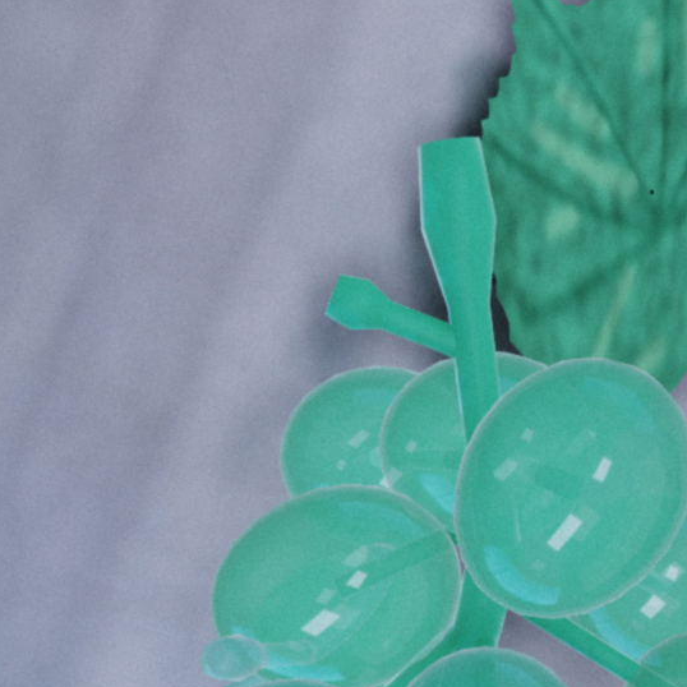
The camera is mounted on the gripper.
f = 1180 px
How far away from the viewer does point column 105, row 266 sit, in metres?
0.122 m.

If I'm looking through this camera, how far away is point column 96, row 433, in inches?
Its depth is about 4.9 in.

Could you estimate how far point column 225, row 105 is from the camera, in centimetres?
Close to 11.8 cm.

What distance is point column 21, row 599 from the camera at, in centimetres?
It's 13.0 cm away.

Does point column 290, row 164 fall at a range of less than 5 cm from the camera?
no

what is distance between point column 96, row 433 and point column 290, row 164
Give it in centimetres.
Best guess: 3.5 cm.

